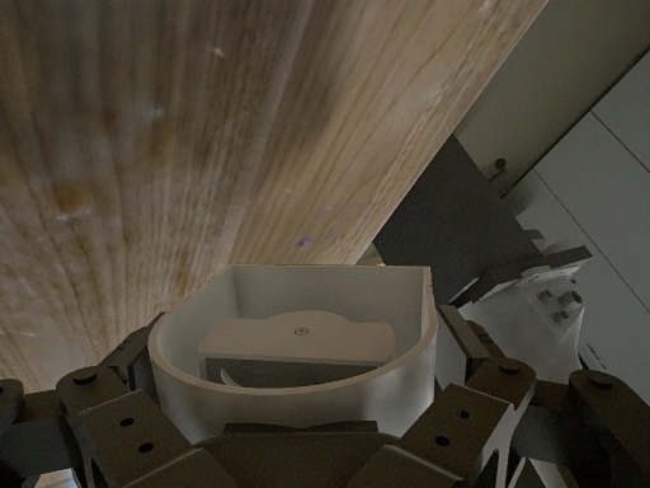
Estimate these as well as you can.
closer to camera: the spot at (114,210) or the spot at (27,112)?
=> the spot at (27,112)
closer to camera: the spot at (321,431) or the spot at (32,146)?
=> the spot at (321,431)
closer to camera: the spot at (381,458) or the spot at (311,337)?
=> the spot at (381,458)
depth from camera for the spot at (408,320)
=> about 16.8 cm
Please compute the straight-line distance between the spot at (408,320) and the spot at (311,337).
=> about 5.4 cm
